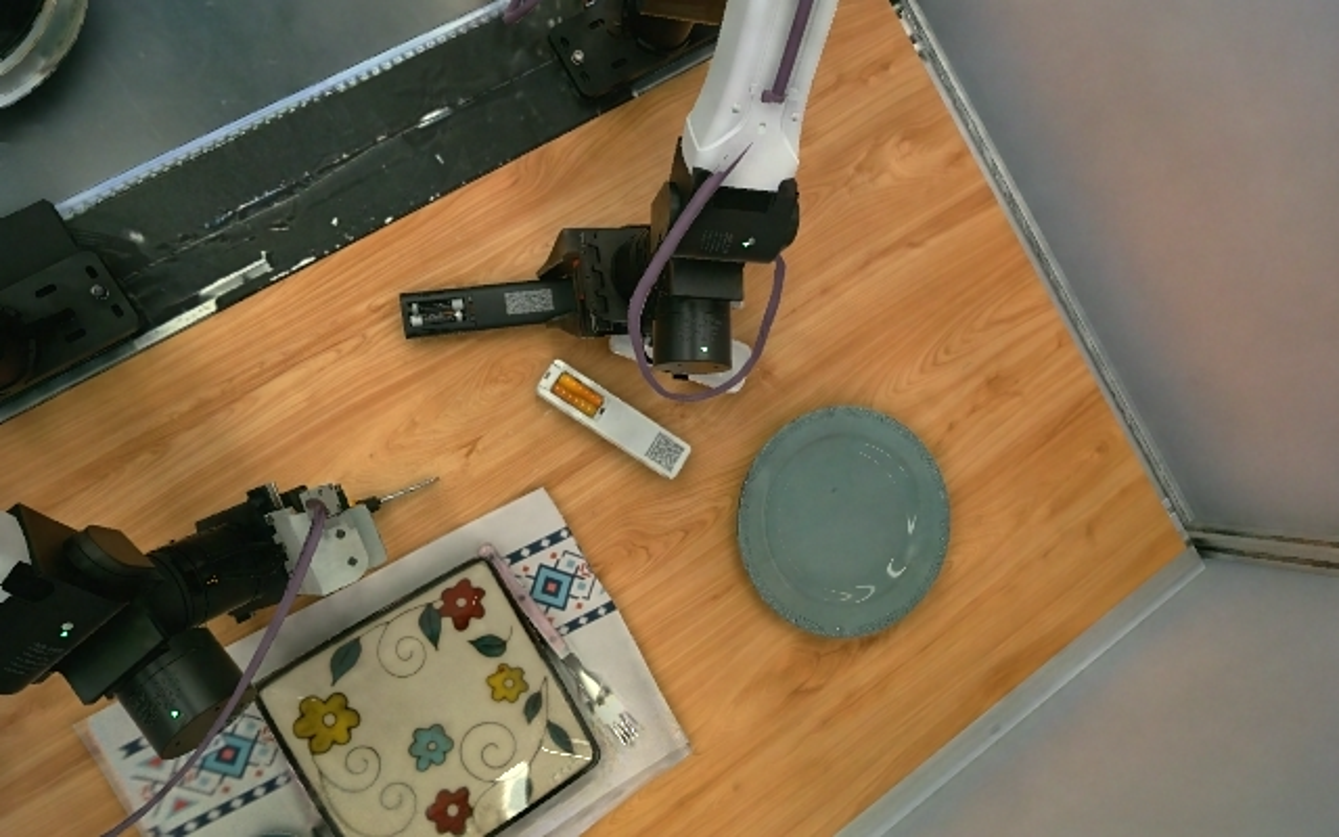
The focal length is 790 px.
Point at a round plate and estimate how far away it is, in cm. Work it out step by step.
Pixel: (833, 484)
Opposite edges: (843, 405), (843, 638)
Span in the image = 638 - 405 = 233 px
Physical span ≈ 22.2 cm
Depth = focal length · physical span / span in the image = 790 · 22.2 / 233 = 75.3 cm
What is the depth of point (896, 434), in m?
0.776
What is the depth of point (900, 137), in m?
0.811
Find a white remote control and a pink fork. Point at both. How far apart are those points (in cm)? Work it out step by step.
White remote control: at (616, 425), depth ≈ 70.8 cm
Pink fork: at (588, 685), depth ≈ 70.9 cm
Difference in the image plane ≈ 23.5 cm
Depth difference = 70.9 - 70.8 = 0.1 cm
Straight-line distance = √(difference in the image plane² + depth difference²) = √(23.5² + 0.1²) = 23.5 cm
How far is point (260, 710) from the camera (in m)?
0.631
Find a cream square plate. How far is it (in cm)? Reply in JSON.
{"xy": [404, 679], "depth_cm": 66.8}
